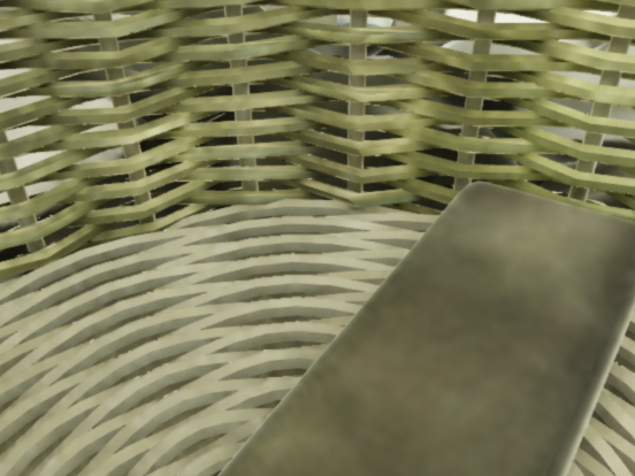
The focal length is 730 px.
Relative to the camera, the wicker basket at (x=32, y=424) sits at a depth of 11.9 centimetres.
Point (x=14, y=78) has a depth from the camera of 13.7 centimetres.
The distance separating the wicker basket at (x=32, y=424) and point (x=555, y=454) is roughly 8.1 centimetres.
